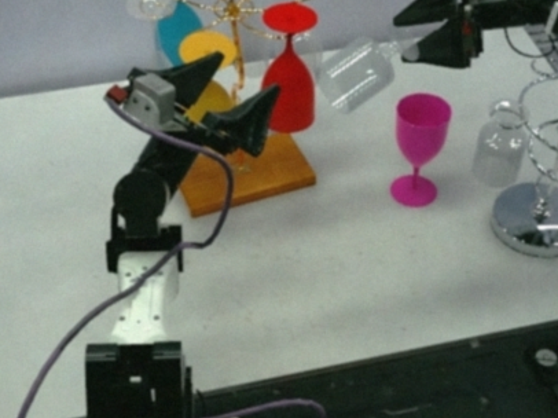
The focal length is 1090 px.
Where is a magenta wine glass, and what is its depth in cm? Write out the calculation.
Pixel: (421, 138)
Opposite edges: (417, 207), (425, 93)
Size in pixels = √((425 − 417)² + (207 − 93)²) = 114 px
True size ≈ 18.3 cm
Distance = focal length × true size / size in pixels = 1090 × 18.3 / 114 = 175.0 cm
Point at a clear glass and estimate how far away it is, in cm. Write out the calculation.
Pixel: (369, 73)
Opposite edges: (325, 96), (410, 34)
Size in pixels = √((410 − 325)² + (96 − 34)²) = 105 px
True size ≈ 12.8 cm
Distance = focal length × true size / size in pixels = 1090 × 12.8 / 105 = 132.9 cm
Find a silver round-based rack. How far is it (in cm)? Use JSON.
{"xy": [547, 213], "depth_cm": 167.1}
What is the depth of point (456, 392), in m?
1.47
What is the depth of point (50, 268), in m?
1.62
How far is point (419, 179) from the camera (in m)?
1.76
